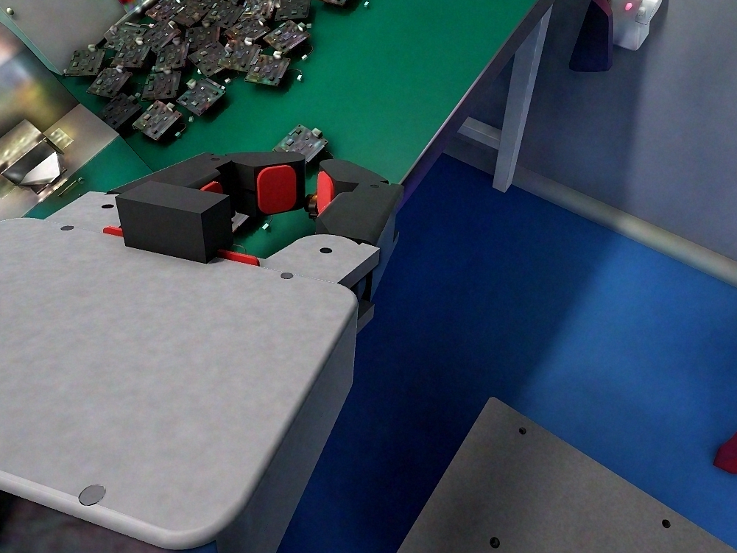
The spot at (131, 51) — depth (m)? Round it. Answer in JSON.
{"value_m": 0.53}

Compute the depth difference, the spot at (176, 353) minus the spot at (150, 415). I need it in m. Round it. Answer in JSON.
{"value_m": 0.02}

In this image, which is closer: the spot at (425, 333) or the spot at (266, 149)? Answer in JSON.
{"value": "spot at (266, 149)"}

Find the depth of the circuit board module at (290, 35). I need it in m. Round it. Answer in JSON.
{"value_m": 0.50}

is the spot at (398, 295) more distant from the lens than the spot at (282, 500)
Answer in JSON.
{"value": true}

